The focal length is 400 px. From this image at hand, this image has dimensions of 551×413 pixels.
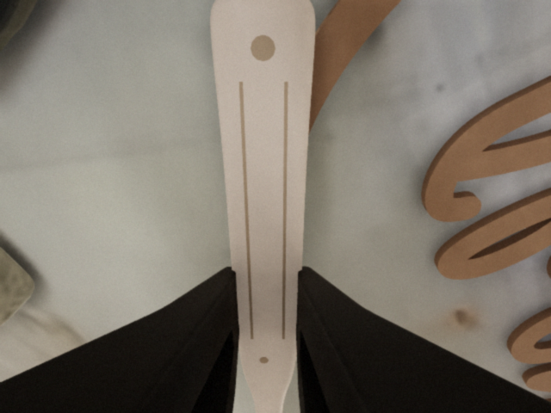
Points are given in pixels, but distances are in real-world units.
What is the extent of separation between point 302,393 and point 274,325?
0.72 inches

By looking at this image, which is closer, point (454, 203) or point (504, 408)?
point (504, 408)

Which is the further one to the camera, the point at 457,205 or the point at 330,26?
the point at 457,205

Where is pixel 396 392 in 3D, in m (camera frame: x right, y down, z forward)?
(0.010, 0.015, 0.033)

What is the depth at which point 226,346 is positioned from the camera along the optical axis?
0.259 feet

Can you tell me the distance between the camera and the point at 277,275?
3.27 inches

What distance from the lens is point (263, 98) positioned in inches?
2.56

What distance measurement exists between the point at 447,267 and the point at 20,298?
0.409ft

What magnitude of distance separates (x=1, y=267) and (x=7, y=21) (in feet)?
0.221

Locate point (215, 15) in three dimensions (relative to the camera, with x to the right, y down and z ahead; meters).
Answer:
(-0.009, -0.028, 0.059)

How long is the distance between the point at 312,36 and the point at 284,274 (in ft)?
0.150

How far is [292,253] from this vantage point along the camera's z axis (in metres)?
0.080

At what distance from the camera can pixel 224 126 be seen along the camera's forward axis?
68 millimetres

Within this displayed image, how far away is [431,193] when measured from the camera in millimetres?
107

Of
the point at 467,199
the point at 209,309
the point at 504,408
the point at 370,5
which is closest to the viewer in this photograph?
the point at 504,408

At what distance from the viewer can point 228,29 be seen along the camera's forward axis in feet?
0.197

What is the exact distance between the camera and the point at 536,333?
134mm
